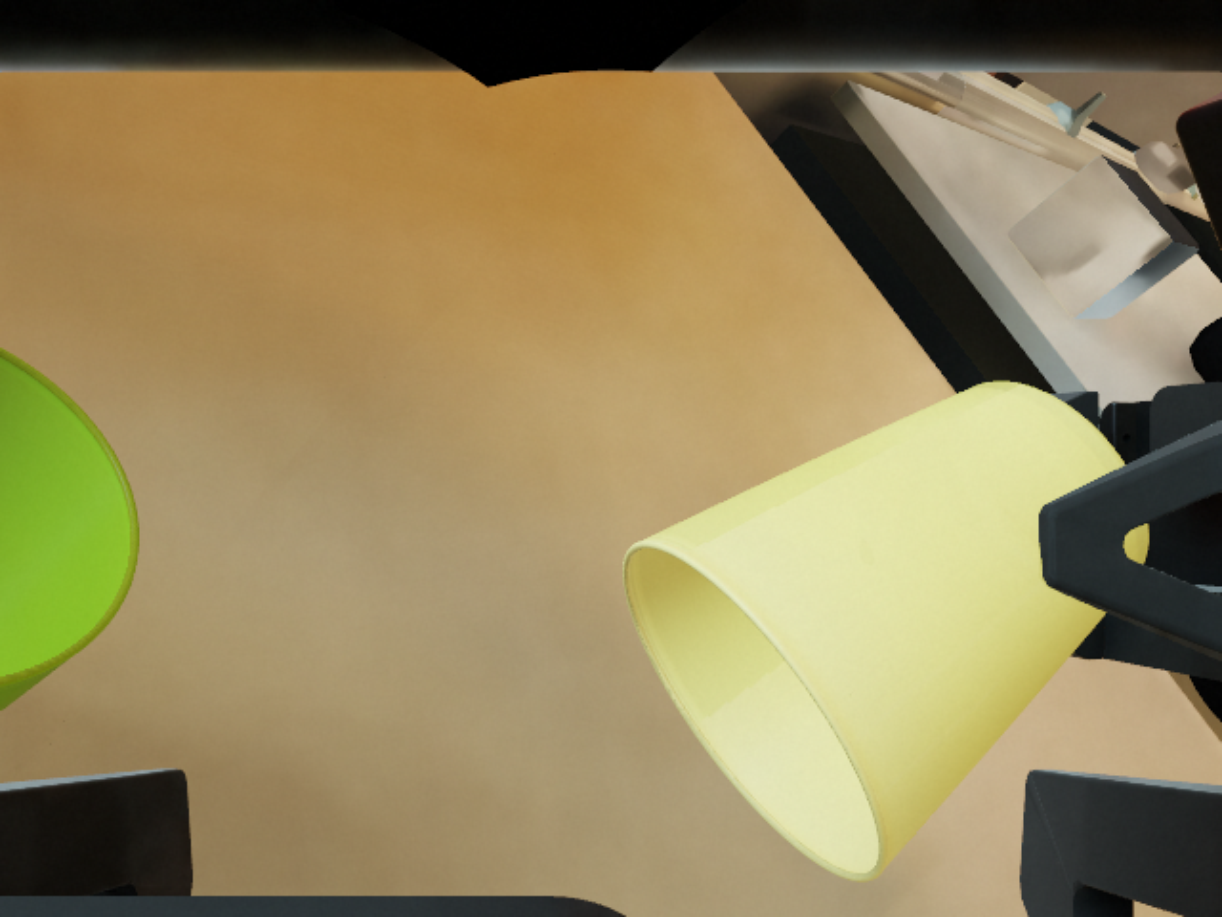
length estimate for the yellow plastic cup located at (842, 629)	0.11 meters
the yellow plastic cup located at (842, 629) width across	0.06 meters
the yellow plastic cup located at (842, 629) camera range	0.21 meters
